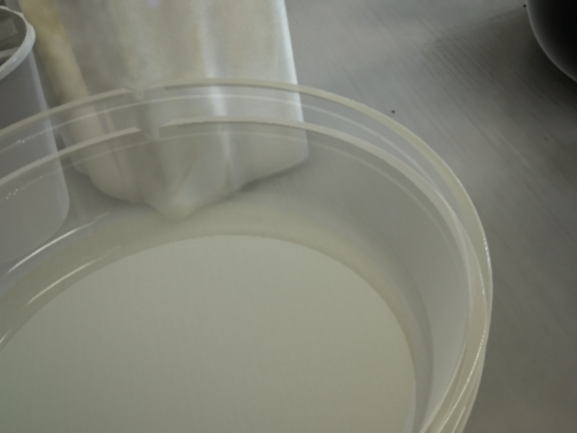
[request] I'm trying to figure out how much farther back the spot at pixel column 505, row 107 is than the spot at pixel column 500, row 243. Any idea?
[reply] about 9.0 cm
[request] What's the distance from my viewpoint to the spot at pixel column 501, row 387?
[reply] about 30.8 cm
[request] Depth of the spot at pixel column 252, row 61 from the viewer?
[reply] about 39.1 cm
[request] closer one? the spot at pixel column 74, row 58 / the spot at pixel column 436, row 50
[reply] the spot at pixel column 74, row 58
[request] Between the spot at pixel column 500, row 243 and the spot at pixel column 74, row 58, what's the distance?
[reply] about 23.9 cm
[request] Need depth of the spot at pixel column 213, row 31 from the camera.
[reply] about 37.0 cm
